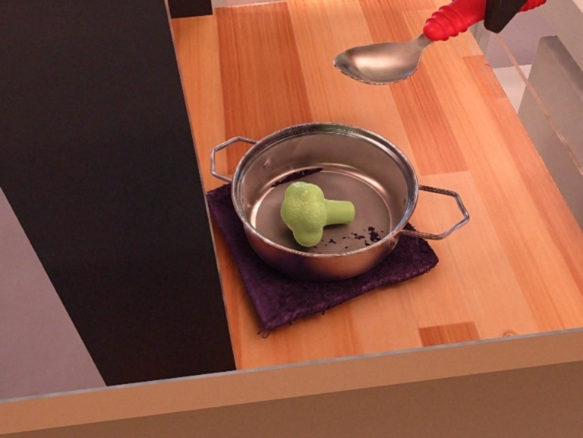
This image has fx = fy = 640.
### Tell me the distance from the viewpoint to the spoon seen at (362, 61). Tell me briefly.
Roughly 31 cm from the viewpoint.

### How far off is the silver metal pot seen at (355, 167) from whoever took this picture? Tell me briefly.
Close to 38 cm.

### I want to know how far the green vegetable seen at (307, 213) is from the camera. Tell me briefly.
Approximately 33 cm.

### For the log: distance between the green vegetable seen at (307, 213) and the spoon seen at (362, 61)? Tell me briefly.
Estimated: 8 cm.

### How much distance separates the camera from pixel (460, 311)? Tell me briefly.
Maybe 33 cm.

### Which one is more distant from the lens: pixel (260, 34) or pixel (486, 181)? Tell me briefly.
Pixel (260, 34), I'd say.

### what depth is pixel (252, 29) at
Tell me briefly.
Maybe 51 cm.

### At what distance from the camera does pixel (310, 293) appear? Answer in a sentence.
I'd estimate 33 cm.

